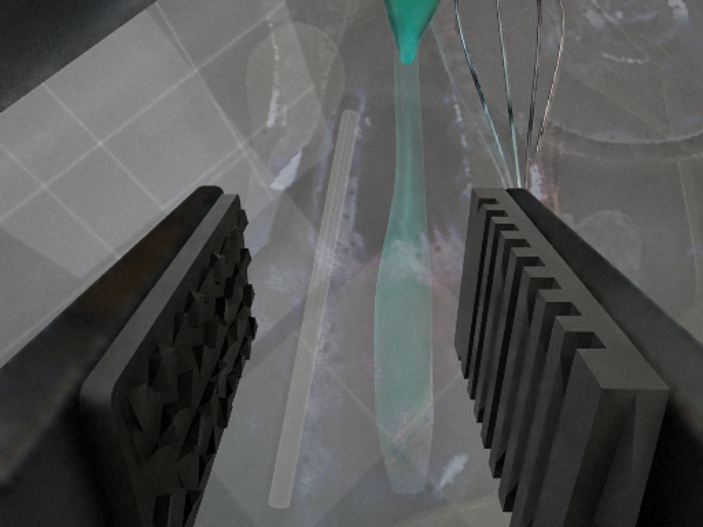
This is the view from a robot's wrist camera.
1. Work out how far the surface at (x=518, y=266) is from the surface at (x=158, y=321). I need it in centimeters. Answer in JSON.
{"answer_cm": 3.1}
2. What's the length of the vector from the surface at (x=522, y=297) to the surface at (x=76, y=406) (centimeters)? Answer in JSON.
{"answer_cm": 3.5}
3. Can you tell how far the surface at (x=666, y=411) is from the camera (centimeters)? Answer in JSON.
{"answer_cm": 3.0}
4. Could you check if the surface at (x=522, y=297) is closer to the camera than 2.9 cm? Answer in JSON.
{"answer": false}
